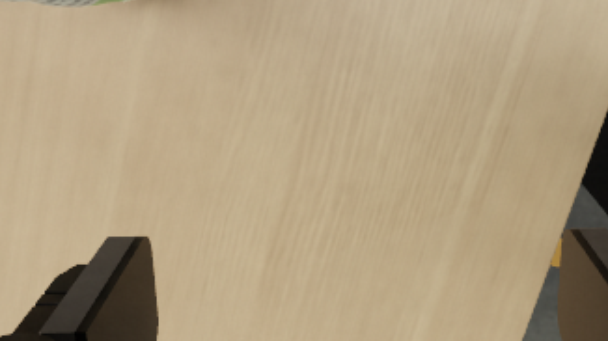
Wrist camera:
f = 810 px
[request] How far does the camera sit from the spot at pixel column 316, row 177? (Unit: centimeters)
[reply] 45.3 centimeters
[request] Can you tell how far the spot at pixel column 198, row 284 is from the camera? (Unit: centimeters)
[reply] 47.8 centimeters
[request] What's the z-distance of the spot at pixel column 556, row 82 from the camera? (Unit: centimeters)
[reply] 43.0 centimeters
